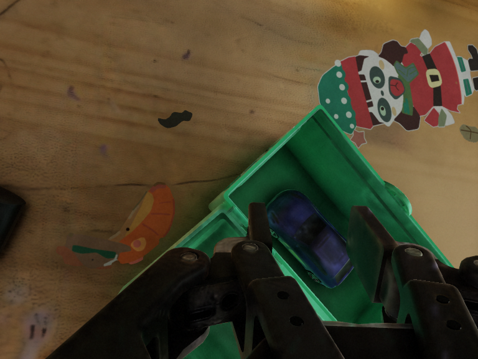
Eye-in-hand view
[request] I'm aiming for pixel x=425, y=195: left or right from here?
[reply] right
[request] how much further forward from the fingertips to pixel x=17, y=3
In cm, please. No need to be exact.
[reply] 10
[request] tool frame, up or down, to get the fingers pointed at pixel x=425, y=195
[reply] down
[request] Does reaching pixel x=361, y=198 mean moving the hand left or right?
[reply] right
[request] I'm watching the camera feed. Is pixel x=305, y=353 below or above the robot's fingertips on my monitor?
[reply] below
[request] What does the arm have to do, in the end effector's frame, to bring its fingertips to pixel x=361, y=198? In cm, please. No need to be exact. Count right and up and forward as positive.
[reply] [5, -2, 8]
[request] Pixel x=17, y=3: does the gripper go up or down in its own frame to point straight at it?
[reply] up
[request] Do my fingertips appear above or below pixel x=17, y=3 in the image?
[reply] below
